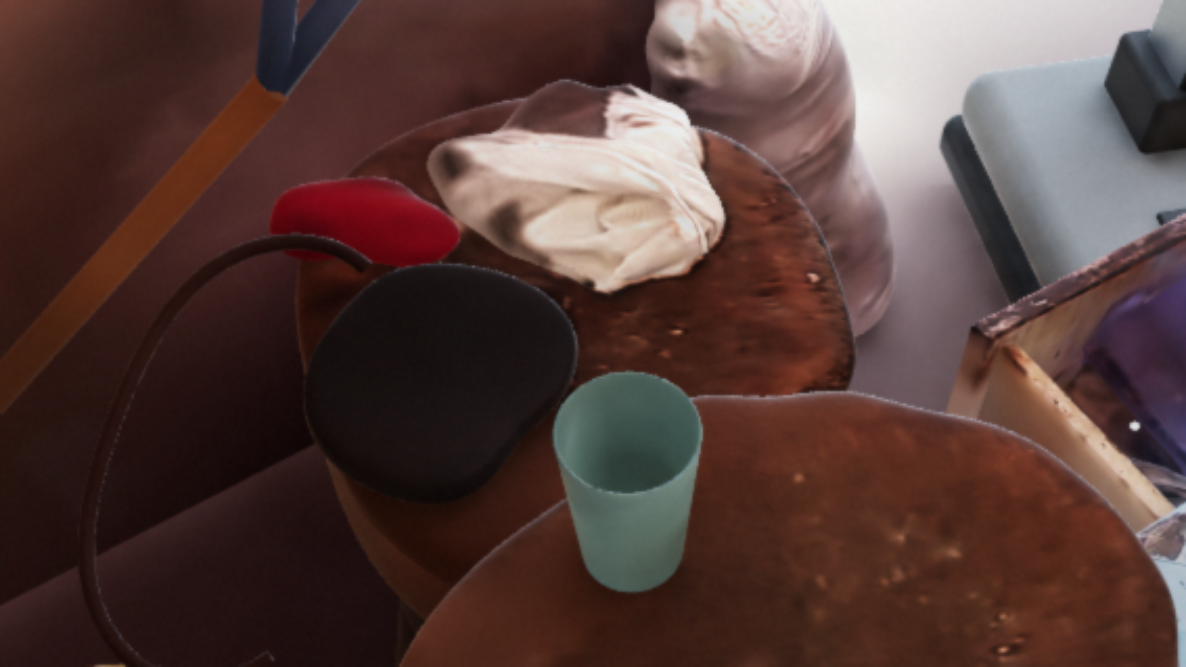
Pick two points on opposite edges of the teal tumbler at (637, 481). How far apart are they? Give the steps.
Actual size ≈ 6.7 cm
Endpoints: (563, 481), (693, 481)
Size in pixels = 693 - 563 = 130 px
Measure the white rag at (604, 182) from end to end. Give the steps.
Actual size ≈ 18.5 cm
Endpoints: (489, 240), (690, 140)
Size in pixels = √((690 - 489)² + (240 - 140)²) = 225 px
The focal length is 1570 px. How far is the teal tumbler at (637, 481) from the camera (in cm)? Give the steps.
Depth = focal length × actual size / size in pixels = 1570 × 6.7 / 130 = 80.9 cm
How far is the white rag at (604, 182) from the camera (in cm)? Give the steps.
Depth = focal length × actual size / size in pixels = 1570 × 18.5 / 225 = 129.1 cm
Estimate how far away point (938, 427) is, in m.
0.984
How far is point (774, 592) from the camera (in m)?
0.895
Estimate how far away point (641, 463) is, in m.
0.890
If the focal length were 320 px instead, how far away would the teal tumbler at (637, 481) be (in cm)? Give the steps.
Depth = focal length × actual size / size in pixels = 320 × 6.7 / 130 = 16.5 cm
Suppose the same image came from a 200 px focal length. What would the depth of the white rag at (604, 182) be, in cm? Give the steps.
Depth = focal length × actual size / size in pixels = 200 × 18.5 / 225 = 16.4 cm
